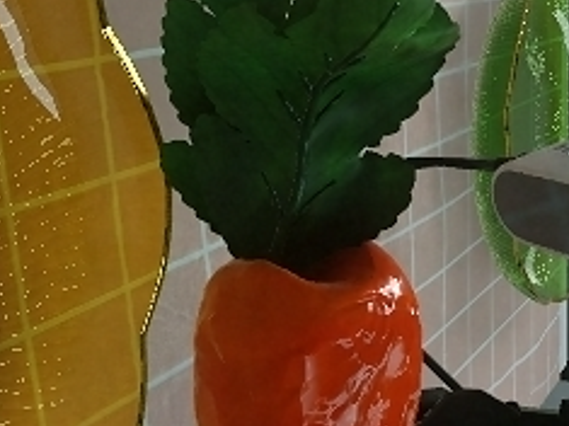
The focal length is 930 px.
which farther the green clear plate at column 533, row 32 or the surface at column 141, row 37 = The green clear plate at column 533, row 32
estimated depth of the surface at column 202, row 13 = 16.1cm
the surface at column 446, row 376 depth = 36.4cm
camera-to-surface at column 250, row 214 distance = 15.6cm
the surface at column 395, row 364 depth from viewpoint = 15.0cm
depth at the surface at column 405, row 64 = 14.3cm
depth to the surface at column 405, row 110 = 15.0cm
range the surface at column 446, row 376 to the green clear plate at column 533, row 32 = 40.0cm
